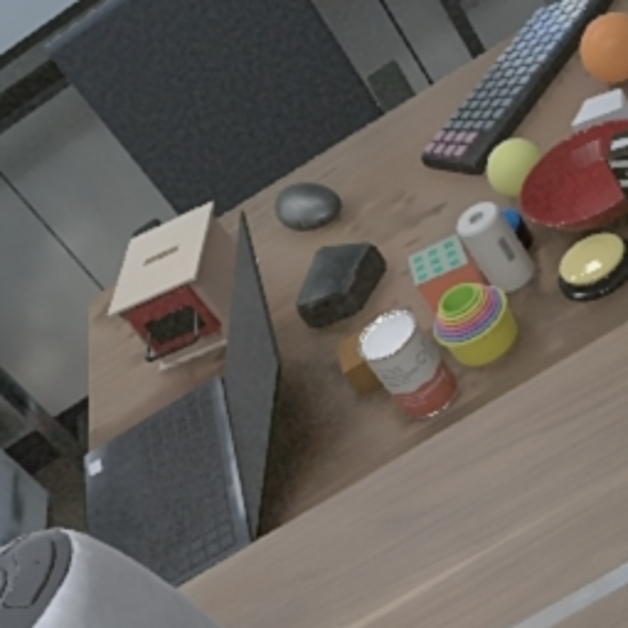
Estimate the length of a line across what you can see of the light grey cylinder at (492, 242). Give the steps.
True span ≈ 10.1 cm
Edge pixels: (470, 208), (521, 287)
Span in the image = √((521 - 470)² + (287 - 208)²) = 94 px
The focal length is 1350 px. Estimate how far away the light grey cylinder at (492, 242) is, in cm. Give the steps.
Depth = focal length × true span / span in the image = 1350 × 10.1 / 94 = 145.1 cm
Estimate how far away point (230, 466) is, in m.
1.48
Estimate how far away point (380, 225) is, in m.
1.67
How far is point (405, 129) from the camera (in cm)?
179.1
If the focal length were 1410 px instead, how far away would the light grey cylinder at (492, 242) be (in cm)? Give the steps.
Depth = focal length × true span / span in the image = 1410 × 10.1 / 94 = 151.5 cm
